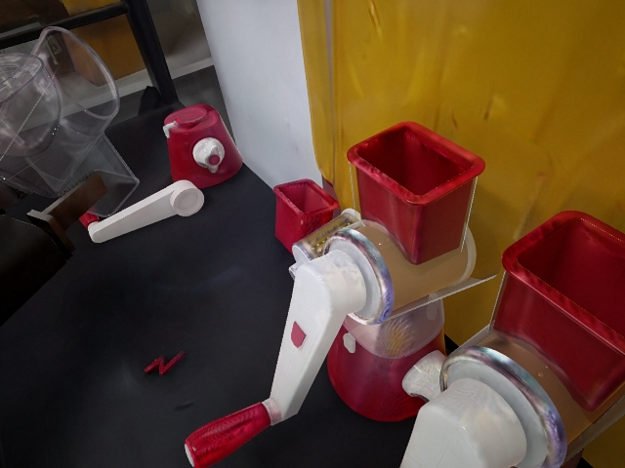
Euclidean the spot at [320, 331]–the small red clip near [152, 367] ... 236 millimeters
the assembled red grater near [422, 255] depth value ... 265 millimeters
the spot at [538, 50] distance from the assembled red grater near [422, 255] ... 129 millimeters
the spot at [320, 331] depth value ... 275 millimeters
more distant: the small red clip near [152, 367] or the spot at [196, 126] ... The spot at [196, 126]
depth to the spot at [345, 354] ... 361 millimeters
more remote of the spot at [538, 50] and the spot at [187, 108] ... The spot at [187, 108]
